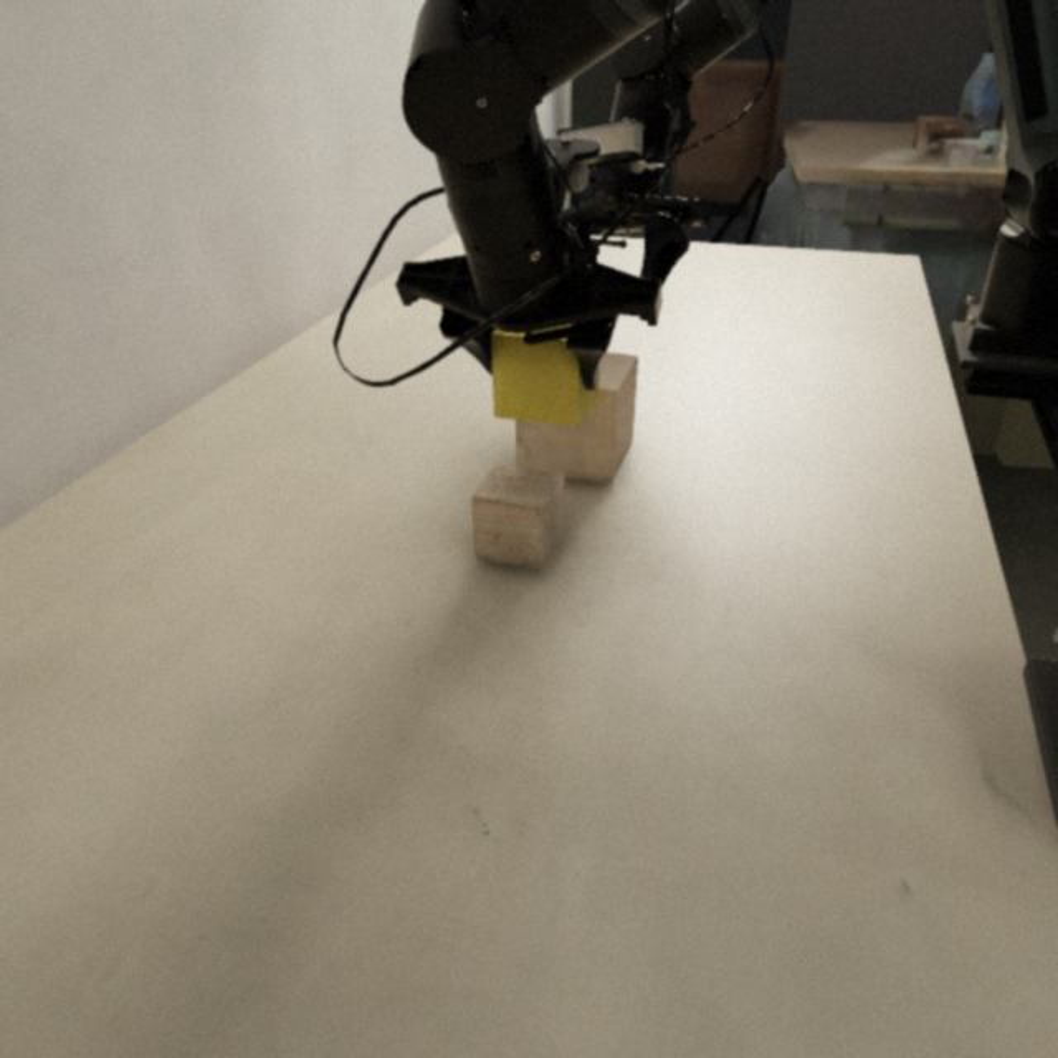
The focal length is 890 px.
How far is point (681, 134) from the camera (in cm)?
39.0
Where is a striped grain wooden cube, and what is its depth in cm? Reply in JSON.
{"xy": [533, 503], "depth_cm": 58.2}
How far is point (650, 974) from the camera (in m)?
0.36
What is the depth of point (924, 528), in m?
0.65
